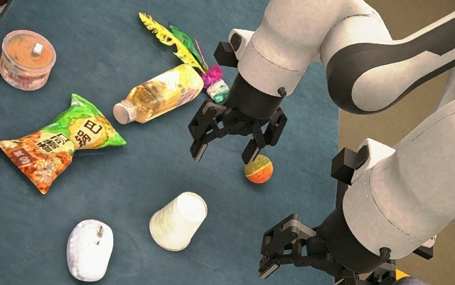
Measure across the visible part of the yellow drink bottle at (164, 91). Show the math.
True size ≈ 6.8 cm
Opposite edges: (157, 76), (173, 108)
Size in pixels = sqrt((173 - 157)^2 + (108 - 76)^2) = 36 px
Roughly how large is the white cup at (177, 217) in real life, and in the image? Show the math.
True size ≈ 10.0 cm
Opposite edges: (160, 245), (193, 193)
Size in pixels = sqrt((193 - 160)^2 + (245 - 193)^2) = 62 px
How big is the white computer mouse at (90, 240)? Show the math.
True size ≈ 9.6 cm
Opposite edges: (79, 279), (97, 220)
Size in pixels = sqrt((97 - 79)^2 + (279 - 220)^2) = 62 px
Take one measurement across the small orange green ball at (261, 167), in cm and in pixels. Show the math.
True size ≈ 5.2 cm
Opposite edges: (248, 178), (270, 161)
Size in pixels = sqrt((270 - 248)^2 + (178 - 161)^2) = 28 px
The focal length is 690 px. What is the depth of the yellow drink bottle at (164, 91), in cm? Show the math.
Distance from the camera = focal length * true size / size in pixels = 690 * 6.8 / 36 = 130.3 cm
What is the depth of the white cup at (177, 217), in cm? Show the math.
Distance from the camera = focal length * true size / size in pixels = 690 * 10.0 / 62 = 111.3 cm
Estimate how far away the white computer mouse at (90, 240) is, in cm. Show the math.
Distance from the camera = focal length * true size / size in pixels = 690 * 9.6 / 62 = 106.8 cm
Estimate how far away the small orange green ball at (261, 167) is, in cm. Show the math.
Distance from the camera = focal length * true size / size in pixels = 690 * 5.2 / 28 = 128.1 cm
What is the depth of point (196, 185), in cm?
121.6
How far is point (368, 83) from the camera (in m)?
0.84
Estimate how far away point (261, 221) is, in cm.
124.4
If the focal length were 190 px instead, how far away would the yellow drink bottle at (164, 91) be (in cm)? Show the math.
Distance from the camera = focal length * true size / size in pixels = 190 * 6.8 / 36 = 35.9 cm
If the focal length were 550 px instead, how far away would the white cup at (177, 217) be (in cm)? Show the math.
Distance from the camera = focal length * true size / size in pixels = 550 * 10.0 / 62 = 88.7 cm
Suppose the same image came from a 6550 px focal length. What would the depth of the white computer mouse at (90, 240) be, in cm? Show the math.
Distance from the camera = focal length * true size / size in pixels = 6550 * 9.6 / 62 = 1014.2 cm
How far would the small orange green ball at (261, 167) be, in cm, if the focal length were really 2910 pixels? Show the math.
Distance from the camera = focal length * true size / size in pixels = 2910 * 5.2 / 28 = 540.4 cm
